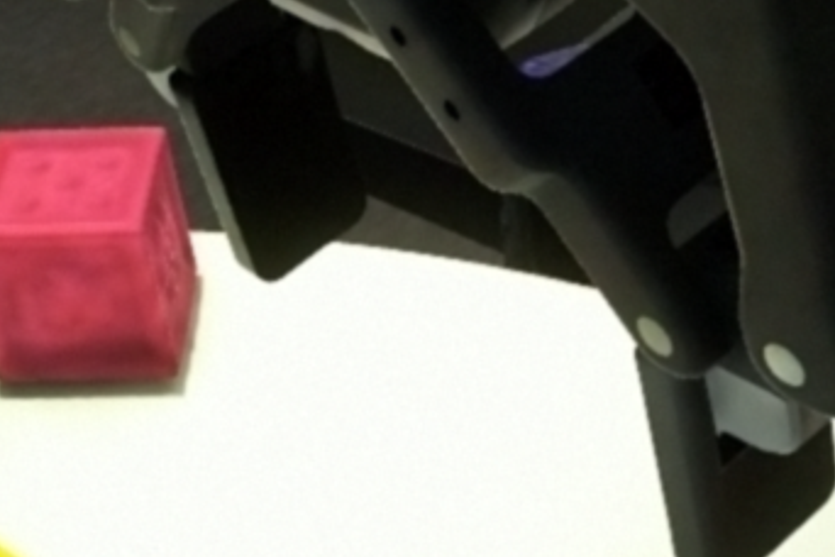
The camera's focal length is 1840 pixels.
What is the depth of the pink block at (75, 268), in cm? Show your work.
Actual size ~ 7.6 cm
Opposite edges: (73, 129), (77, 378)
Size in the image = sqrt((77 - 73)**2 + (378 - 129)**2) = 249 px
Distance from the camera = focal length * actual size / size in the image = 1840 * 7.6 / 249 = 56.2 cm
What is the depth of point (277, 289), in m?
0.58
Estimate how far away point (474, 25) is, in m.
0.18
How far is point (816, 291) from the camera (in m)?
0.16
